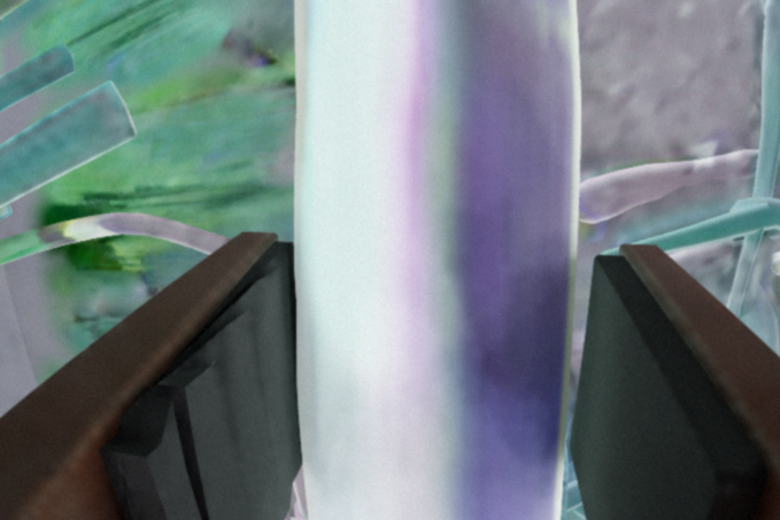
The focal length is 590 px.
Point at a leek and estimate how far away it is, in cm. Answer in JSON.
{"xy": [489, 36], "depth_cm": 4.9}
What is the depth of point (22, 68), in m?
0.189
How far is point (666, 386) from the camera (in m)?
0.037
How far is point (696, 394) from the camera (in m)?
0.035
